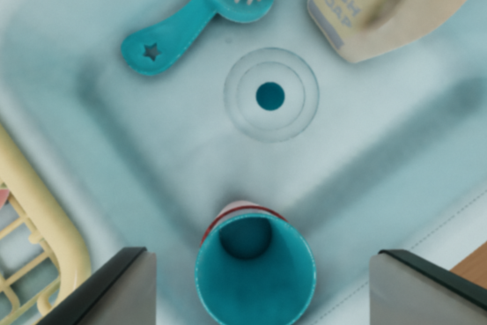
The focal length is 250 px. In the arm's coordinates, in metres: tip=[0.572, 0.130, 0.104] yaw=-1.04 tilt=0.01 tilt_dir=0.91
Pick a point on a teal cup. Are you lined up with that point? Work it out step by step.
Teal cup: at (247, 267)
Where the gripper would land: (241, 230)
Gap right in the image ≈ 0.003 m
Gap up in the image ≈ -0.017 m
Image right, in the arm's axes = (cos(yaw), sin(yaw)) = (cos(-1.04), sin(-1.04)) = (0.506, -0.862)
Image up, in the arm's axes = (-sin(yaw), cos(yaw)) = (0.862, 0.506)
Move = gap right × image right + gap up × image up = 0.003 × (0.506, -0.862) + (-0.017) × (0.862, 0.506) = (-0.013, -0.011) m
Target = tip + move = (0.572, 0.130) + (-0.013, -0.011) = (0.559, 0.119) m
Distance to move = √((-0.013)² + (-0.011)²) = 0.017 m
Lined up (within 0.02 m)? 0.017 < 0.02, so yes
